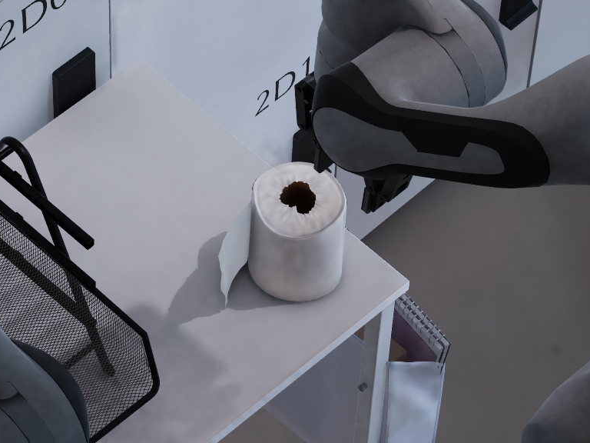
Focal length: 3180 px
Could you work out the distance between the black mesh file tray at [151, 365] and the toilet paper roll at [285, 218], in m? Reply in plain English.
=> The 3D distance between the black mesh file tray at [151, 365] and the toilet paper roll at [285, 218] comes to 0.23 metres.
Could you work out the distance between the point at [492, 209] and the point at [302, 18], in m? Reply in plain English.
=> The 3D distance between the point at [492, 209] and the point at [302, 18] comes to 0.67 metres.
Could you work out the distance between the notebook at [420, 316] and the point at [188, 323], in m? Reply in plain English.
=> The 3D distance between the notebook at [420, 316] and the point at [188, 323] comes to 0.36 metres.
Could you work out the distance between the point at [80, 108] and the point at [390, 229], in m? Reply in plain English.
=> The 3D distance between the point at [80, 108] and the point at [390, 229] comes to 0.95 metres.
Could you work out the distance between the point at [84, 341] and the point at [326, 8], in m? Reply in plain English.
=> The 3D distance between the point at [84, 341] and the point at [326, 8] comes to 0.58 metres.
